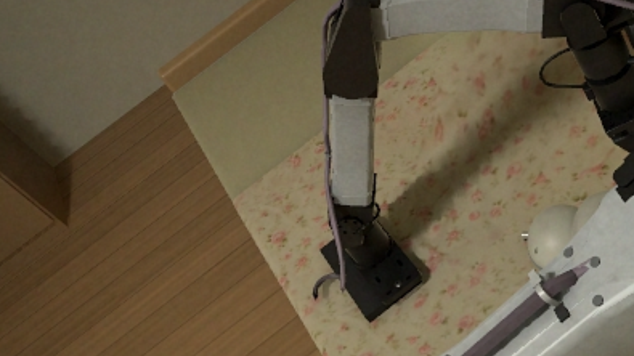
the point at (419, 45) distance from viewpoint (meters): 1.46
the point at (418, 305) distance from viewpoint (meters): 1.08
the point at (230, 101) distance from viewpoint (meters): 1.68
the point at (198, 130) distance from viewpoint (meters): 1.67
the point at (583, 10) distance from viewpoint (meters): 0.77
the point at (604, 268) distance from viewpoint (meters): 0.33
